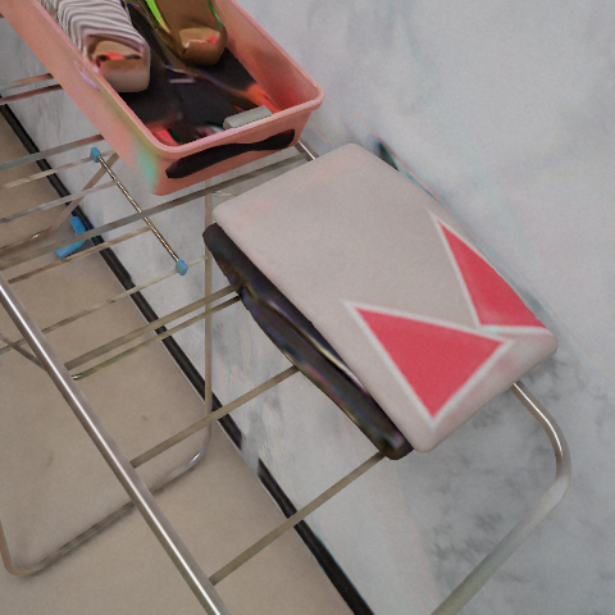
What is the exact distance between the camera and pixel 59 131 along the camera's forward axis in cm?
175.3

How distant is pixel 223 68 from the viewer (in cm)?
96.3

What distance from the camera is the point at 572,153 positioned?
827 millimetres

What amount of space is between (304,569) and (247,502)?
0.578 feet

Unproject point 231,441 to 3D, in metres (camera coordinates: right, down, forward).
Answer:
(-0.168, 0.294, 1.683)

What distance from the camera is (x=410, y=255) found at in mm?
865

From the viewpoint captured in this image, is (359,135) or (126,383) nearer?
(359,135)

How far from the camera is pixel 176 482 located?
1.595 metres

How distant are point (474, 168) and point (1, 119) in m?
1.484

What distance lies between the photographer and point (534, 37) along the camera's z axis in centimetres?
80.4

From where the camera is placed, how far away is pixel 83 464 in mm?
1552

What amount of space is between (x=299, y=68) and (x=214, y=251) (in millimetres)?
270

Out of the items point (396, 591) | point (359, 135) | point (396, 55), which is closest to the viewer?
point (396, 55)

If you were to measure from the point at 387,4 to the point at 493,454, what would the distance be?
631 mm

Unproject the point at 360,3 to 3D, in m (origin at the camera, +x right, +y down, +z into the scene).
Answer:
(0.068, -0.389, 0.954)

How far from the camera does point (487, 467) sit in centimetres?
111.9

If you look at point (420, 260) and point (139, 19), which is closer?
point (420, 260)
